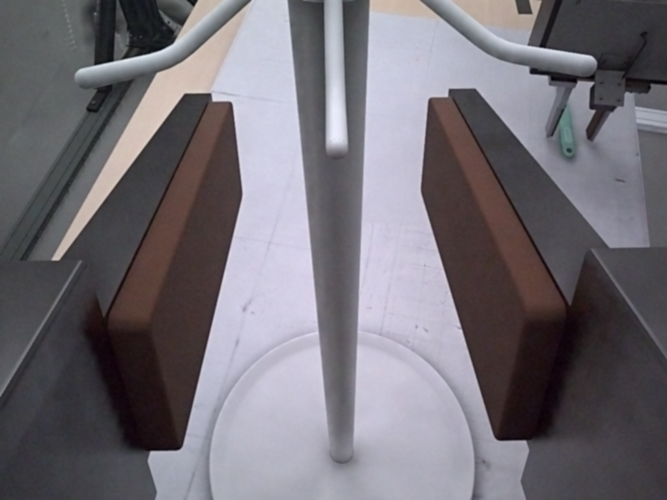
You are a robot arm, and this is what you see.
how far past the surface at column 149, row 277 is the surface at column 298, row 167, depth-wise
Answer in mm. Don't use digits. -> Five hundred eighty-two millimetres.
Along the viewing direction, how far away is the white hanging stand at column 331, row 411 (mm)? Don't use digits. -> Three hundred forty-five millimetres.
How do the green-handled kitchen utensil at column 564, row 122 and the surface at column 76, row 390 compare, which is closer to the camera? -> The surface at column 76, row 390.
How far away does the surface at column 498, row 56 sit from the point where this was shot (mm)? Don't use digits. -> One hundred three millimetres.
I want to know how far the white hanging stand at column 331, row 411 is from the green-handled kitchen utensil at column 564, row 122. Answer in mm. Don't use digits. -> Four hundred seventy-one millimetres.
What's the camera's distance to the surface at column 333, row 129 (mm)? Don't use digits. -> Eighty-six millimetres.
Is the surface at column 301, row 112 at less than 71 millimetres from the camera? Return a boolean. -> False
Measure the surface at column 149, row 277 to the surface at column 298, row 167, straight line. Answer in mm. Don't use digits. -> Five hundred ninety millimetres.
